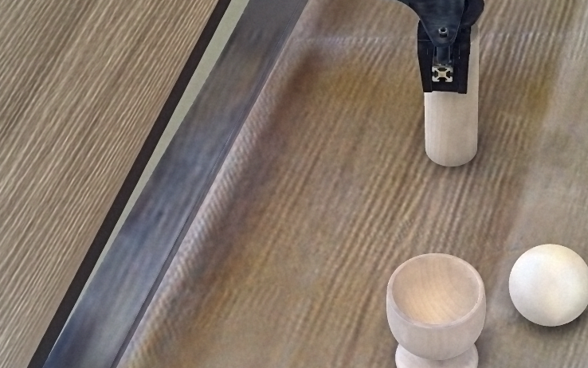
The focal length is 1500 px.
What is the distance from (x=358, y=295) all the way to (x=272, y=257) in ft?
0.180

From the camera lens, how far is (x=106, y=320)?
796 mm

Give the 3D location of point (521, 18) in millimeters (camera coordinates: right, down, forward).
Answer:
(143, -104, 943)

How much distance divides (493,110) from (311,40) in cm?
12.9

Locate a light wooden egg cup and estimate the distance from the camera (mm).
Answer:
(428,297), 754 mm

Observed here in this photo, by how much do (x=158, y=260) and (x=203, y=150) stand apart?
84 mm

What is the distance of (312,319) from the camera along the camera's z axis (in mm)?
794

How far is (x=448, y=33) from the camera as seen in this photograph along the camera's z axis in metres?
0.746

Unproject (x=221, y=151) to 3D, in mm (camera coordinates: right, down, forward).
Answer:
(-42, -19, 873)

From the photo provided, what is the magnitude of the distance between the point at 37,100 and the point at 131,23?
0.068 meters

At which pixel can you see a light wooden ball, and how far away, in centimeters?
(561,291), 74.9 centimeters

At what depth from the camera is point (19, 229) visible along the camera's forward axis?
671 mm

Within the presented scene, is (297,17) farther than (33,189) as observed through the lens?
Yes

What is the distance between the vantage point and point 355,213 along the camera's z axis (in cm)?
84.3

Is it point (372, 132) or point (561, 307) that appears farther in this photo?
point (372, 132)

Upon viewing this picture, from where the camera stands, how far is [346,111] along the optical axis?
89.9 cm

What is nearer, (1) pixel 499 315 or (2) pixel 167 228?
(1) pixel 499 315

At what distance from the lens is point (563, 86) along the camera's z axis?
2.949 feet

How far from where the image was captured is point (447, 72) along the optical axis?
30.02 inches
